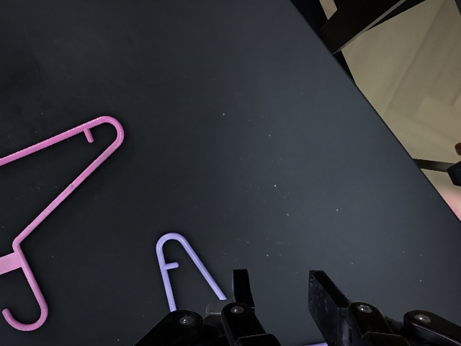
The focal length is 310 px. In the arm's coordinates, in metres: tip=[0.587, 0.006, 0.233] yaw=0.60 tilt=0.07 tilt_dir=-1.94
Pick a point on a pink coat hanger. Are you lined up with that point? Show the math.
Pink coat hanger: at (13, 263)
Where the gripper would land: (253, 202)
Error right in the image: about -0.276 m
Error up in the image: about -0.075 m
Image right, in the arm's axes = (cos(yaw), sin(yaw)) = (cos(0.60), sin(0.60)) = (0.825, 0.565)
Image up, in the arm's axes = (-sin(yaw), cos(yaw)) = (-0.565, 0.825)
Move = error right * image right + error up * image up = -0.276 * (0.825, 0.565) + (-0.075) * (-0.565, 0.825) = (-0.185, -0.218) m
Target = tip + move = (0.587, 0.006) + (-0.185, -0.218) = (0.402, -0.212) m
Length of the move = sqrt((-0.185)^2 + (-0.218)^2) = 0.286 m
Lined up (within 0.02 m)? 0.286 >= 0.02, so no
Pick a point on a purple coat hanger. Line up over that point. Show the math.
Purple coat hanger: at (184, 241)
Where the gripper would land: (253, 202)
Error right in the image: about -0.077 m
Error up in the image: about -0.045 m
Image right, in the arm's axes = (cos(yaw), sin(yaw)) = (cos(0.60), sin(0.60)) = (0.825, 0.565)
Image up, in the arm's axes = (-sin(yaw), cos(yaw)) = (-0.565, 0.825)
Move = error right * image right + error up * image up = -0.077 * (0.825, 0.565) + (-0.045) * (-0.565, 0.825) = (-0.038, -0.081) m
Target = tip + move = (0.587, 0.006) + (-0.038, -0.081) = (0.549, -0.075) m
Length of the move = sqrt((-0.038)^2 + (-0.081)^2) = 0.089 m
Lined up before the move (within 0.02 m)? 0.089 >= 0.02, so no
